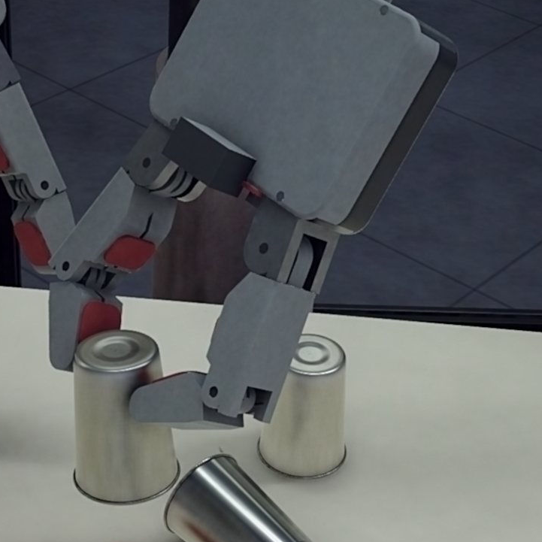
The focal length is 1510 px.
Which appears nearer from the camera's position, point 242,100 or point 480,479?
point 242,100

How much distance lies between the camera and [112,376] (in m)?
0.80

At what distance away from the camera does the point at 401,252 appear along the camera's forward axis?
2664mm

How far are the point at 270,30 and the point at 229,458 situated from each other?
0.28 metres

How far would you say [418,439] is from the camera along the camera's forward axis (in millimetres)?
1045

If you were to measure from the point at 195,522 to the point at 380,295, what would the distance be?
166.1 centimetres

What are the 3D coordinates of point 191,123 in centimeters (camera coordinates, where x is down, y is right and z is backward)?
(-7.6, -4.1, -77.8)

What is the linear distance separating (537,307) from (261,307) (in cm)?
184.5

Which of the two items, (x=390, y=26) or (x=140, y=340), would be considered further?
(x=140, y=340)

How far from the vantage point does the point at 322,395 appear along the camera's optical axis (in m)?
0.97

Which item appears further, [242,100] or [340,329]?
[340,329]

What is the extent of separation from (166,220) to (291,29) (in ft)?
0.46

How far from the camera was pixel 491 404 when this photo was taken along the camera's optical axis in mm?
1082

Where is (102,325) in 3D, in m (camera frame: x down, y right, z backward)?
(0.030, -0.095, -0.849)

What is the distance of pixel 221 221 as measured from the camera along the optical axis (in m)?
1.33

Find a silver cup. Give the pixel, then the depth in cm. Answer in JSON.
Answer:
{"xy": [103, 473], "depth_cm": 82.7}

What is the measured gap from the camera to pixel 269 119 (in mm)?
777

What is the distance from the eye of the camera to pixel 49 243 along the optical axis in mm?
945
